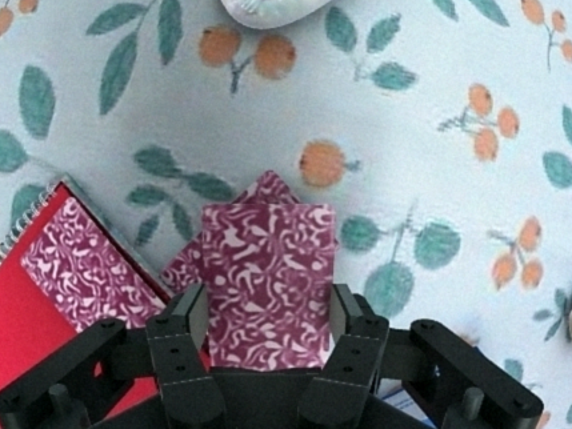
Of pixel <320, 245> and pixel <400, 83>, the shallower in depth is pixel <320, 245>.
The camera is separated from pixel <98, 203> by 19 cm.
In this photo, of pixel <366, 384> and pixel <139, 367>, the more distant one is pixel <139, 367>.
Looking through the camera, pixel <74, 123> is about 18 cm away.
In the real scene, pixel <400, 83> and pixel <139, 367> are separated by 18 cm, point to point.
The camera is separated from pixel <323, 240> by 16 cm.
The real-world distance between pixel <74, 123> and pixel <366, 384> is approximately 19 cm.
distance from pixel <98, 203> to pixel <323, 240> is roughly 13 cm
